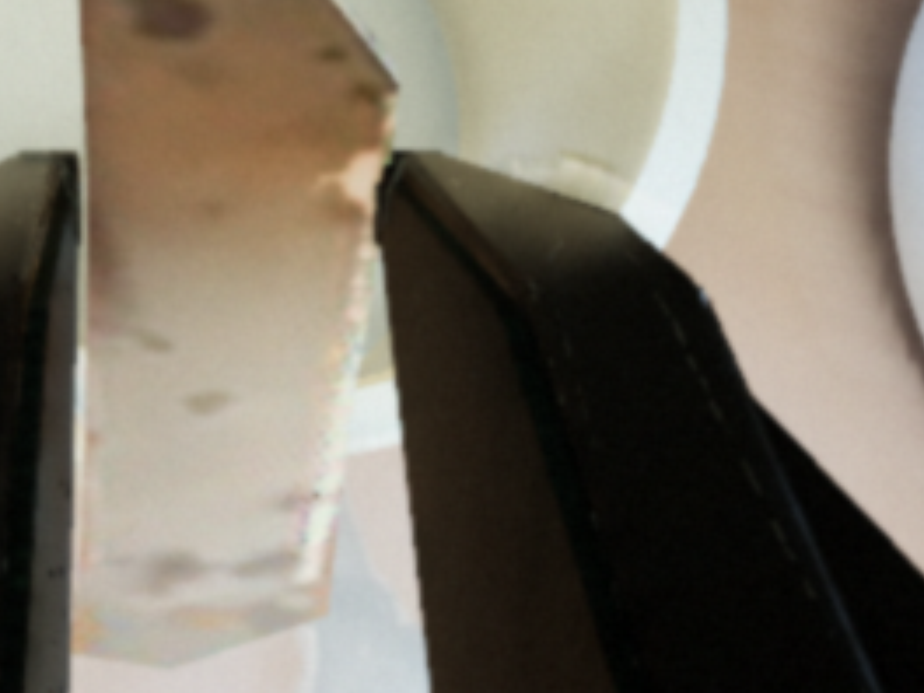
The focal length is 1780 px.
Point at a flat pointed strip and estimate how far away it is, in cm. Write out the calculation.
Position in the image: (246, 176)
Opposite edges: (87, 257), (377, 260)
Size in pixels = √((377 − 87)² + (260 − 257)²) = 290 px
Actual size ≈ 1.7 cm
Distance = focal length × actual size ÷ size in pixels = 1780 × 1.7 ÷ 290 = 10.4 cm
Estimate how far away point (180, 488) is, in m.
0.128
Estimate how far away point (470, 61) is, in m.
0.244
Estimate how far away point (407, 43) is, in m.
0.248
